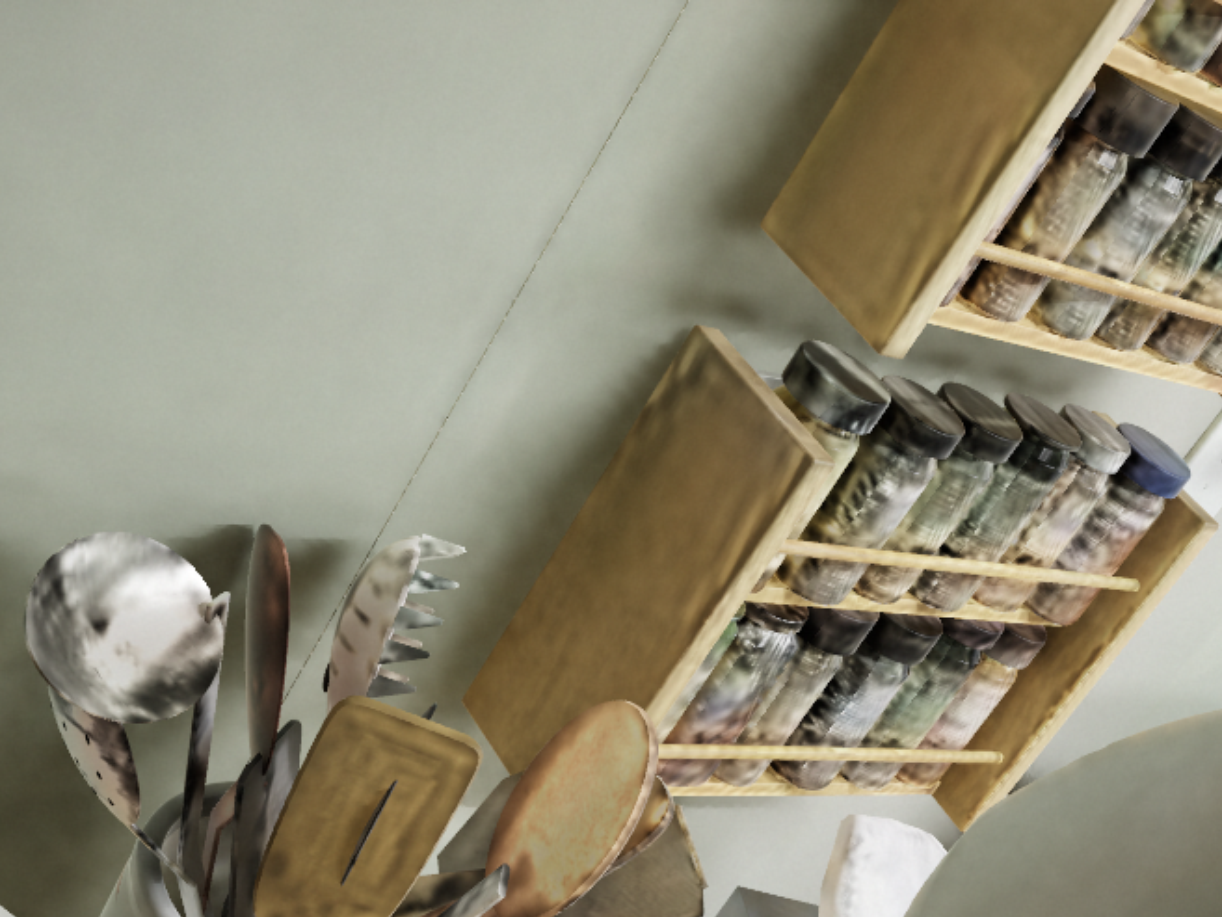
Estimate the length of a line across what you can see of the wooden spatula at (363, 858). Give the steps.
Real span ≈ 6.0 cm
Edges: (279, 816), (414, 883)
Apparent span = √((414 − 279)² + (883 − 816)²) = 151 px
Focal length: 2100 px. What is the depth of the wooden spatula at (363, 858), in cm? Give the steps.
Distance from the camera = focal length × real span / apparent span = 2100 × 6.0 / 151 = 83.4 cm
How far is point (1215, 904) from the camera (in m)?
0.316
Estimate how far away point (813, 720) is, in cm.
109.2
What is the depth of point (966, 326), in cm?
92.0
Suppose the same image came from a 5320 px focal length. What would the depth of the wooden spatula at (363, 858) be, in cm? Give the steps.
Distance from the camera = focal length × real span / apparent span = 5320 × 6.0 / 151 = 211.4 cm
